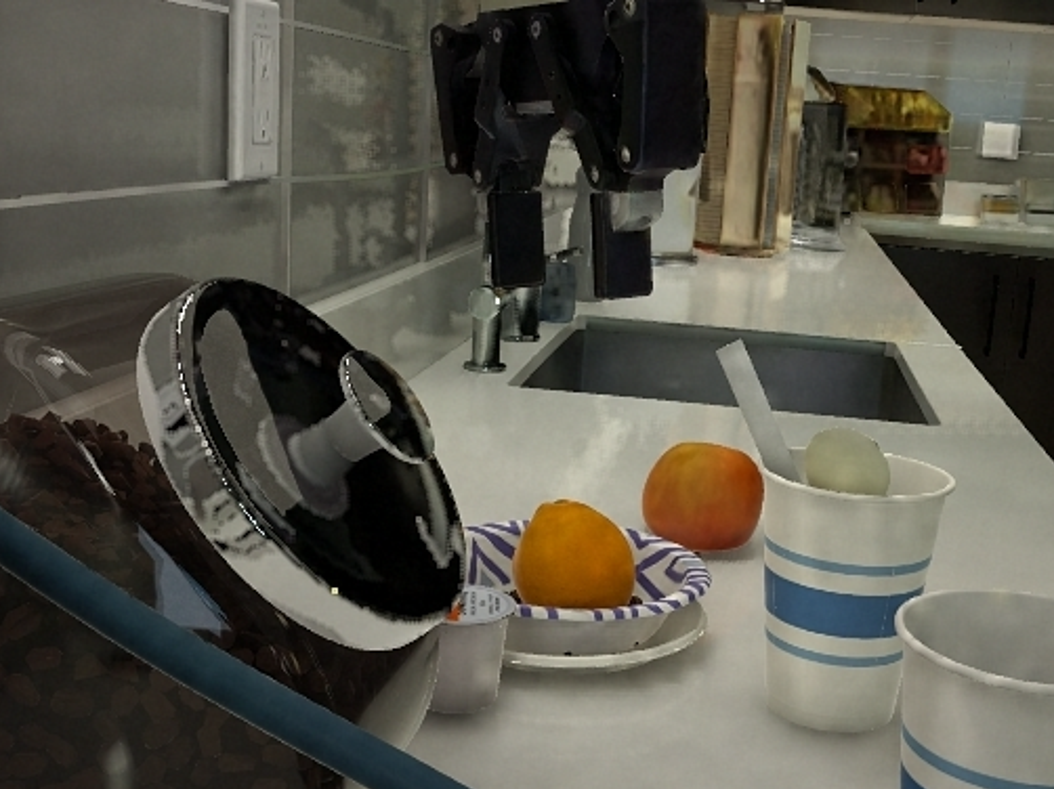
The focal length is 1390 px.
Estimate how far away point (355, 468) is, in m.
0.430
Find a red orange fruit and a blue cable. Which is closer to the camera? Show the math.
Red orange fruit: pixel (723, 513), depth ≈ 84.6 cm
Blue cable: pixel (234, 689), depth ≈ 24.5 cm
Compare the depths: 24.5 < 84.6
Closer to the camera: blue cable
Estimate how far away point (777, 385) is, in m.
1.823
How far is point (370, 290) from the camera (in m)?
1.175
